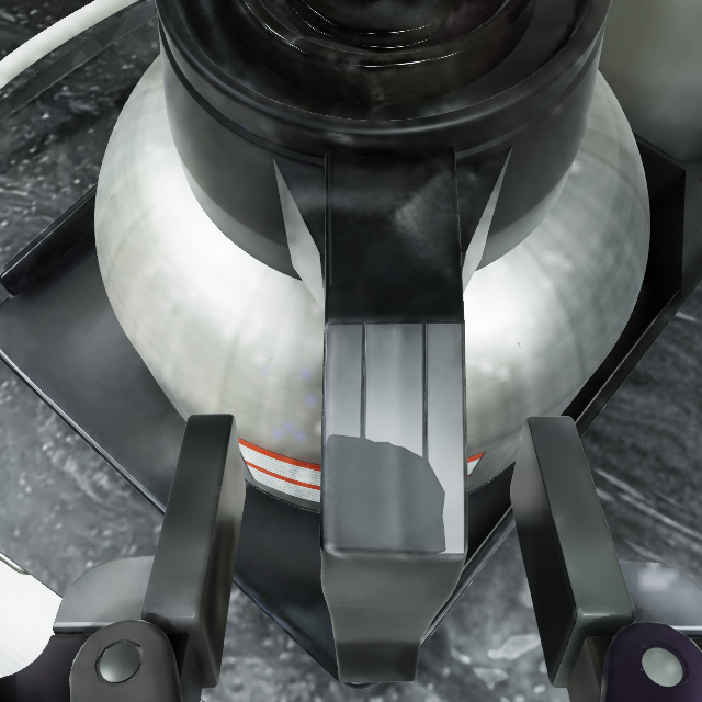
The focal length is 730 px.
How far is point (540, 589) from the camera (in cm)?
11.1
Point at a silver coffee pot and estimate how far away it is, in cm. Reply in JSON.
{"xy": [312, 298], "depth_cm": 16.6}
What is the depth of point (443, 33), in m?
0.14
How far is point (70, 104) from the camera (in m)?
0.35
